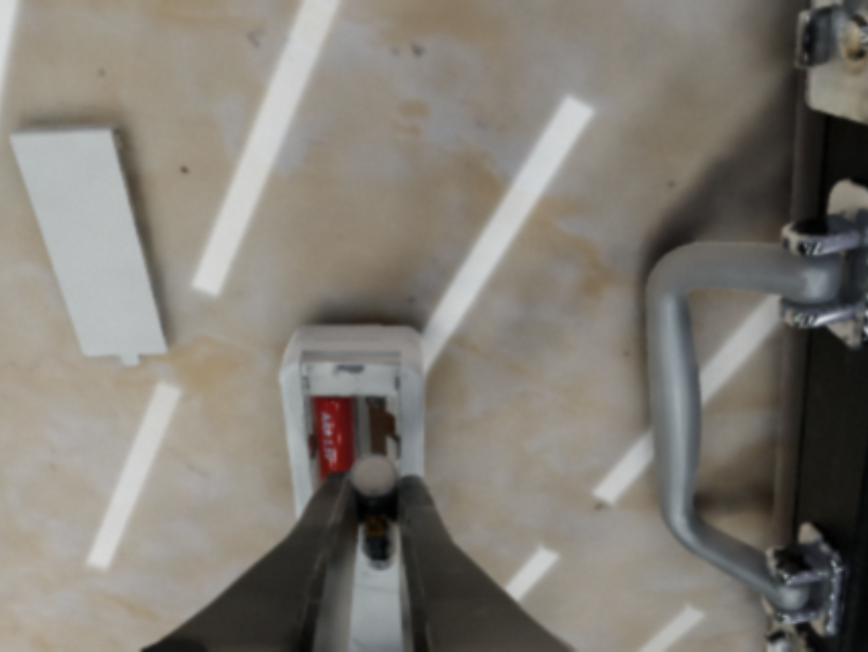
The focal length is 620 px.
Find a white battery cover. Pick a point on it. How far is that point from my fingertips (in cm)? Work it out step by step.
Where the fingertips would meet: pixel (374, 461), depth ≈ 13.7 cm
White battery cover: pixel (51, 170), depth ≈ 14.6 cm
Forward = object depth - fingertip depth = 14.6 - 13.7 = 0.9 cm
Right of the fingertips ≈ -7.6 cm
Down from the fingertips ≈ -6.6 cm
Total distance = √(forward² + right² + down²) = √(0.9² + (-7.6)² + (-6.6)²) = 10.1 cm
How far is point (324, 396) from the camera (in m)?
0.157
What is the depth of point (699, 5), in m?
0.131
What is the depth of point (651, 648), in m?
0.232
